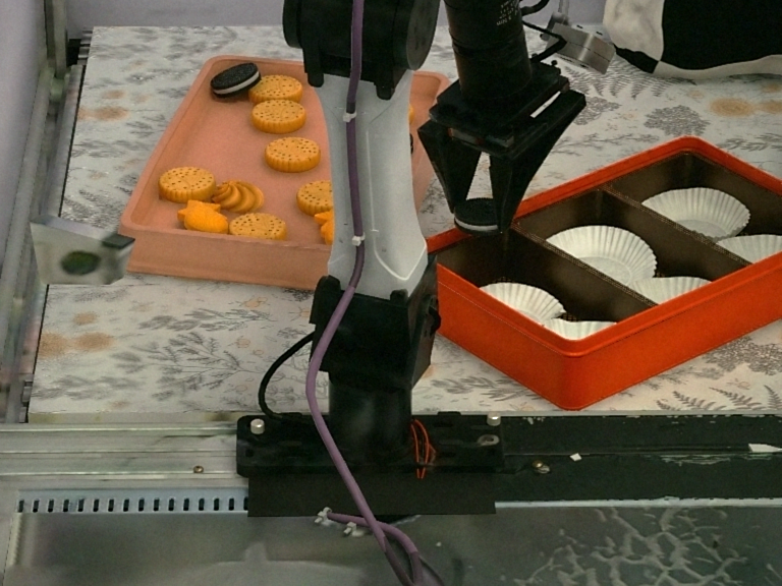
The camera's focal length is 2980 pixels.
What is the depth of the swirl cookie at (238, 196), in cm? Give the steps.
Real size: about 4.2 cm
Opposite edges: (215, 196), (263, 196)
Size in the image = 263 - 215 = 48 px
Depth = focal length * real size / size in the image = 2980 * 4.2 / 48 = 260.8 cm
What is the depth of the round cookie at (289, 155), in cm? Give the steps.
Real size: about 4.9 cm
Opposite edges: (264, 155), (320, 155)
Size in the image = 320 - 264 = 56 px
Depth = focal length * real size / size in the image = 2980 * 4.9 / 56 = 260.8 cm
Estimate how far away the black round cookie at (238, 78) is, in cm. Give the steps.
Real size: about 4.5 cm
Opposite edges: (213, 89), (258, 71)
Size in the image = sqrt((258 - 213)^2 + (89 - 71)^2) = 48 px
Depth = focal length * real size / size in the image = 2980 * 4.5 / 48 = 279.4 cm
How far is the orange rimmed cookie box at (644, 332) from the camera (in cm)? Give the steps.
Real size: about 25.3 cm
Opposite edges: (448, 339), (760, 328)
Size in the image = sqrt((760 - 448)^2 + (339 - 328)^2) = 312 px
Depth = focal length * real size / size in the image = 2980 * 25.3 / 312 = 241.6 cm
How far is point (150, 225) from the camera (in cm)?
251.9
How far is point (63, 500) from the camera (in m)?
2.20
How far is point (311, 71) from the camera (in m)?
2.04
